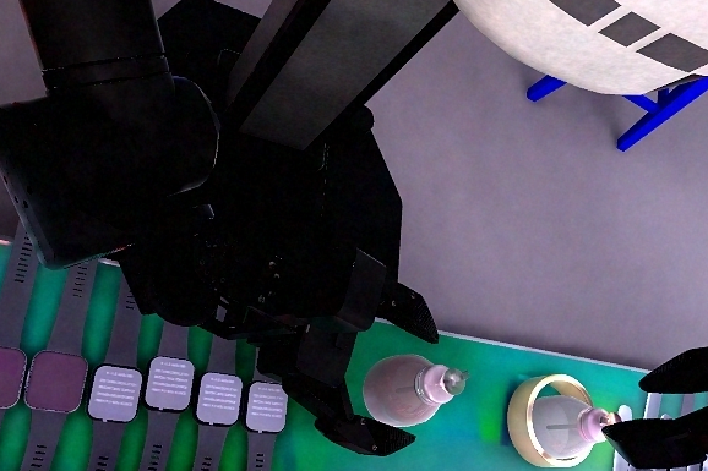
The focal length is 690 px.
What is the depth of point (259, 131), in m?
0.998
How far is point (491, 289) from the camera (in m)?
1.698
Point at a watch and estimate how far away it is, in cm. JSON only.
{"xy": [5, 360], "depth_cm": 49.9}
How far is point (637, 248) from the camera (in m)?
1.994
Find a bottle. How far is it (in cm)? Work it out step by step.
Pixel: (390, 376)
Opposite edges: (394, 356), (405, 426)
Size in pixels = √((405 - 394)² + (426 - 356)²) = 71 px
True size ≈ 6.5 cm
Depth = focal length · true size / size in pixels = 690 · 6.5 / 71 = 63.2 cm
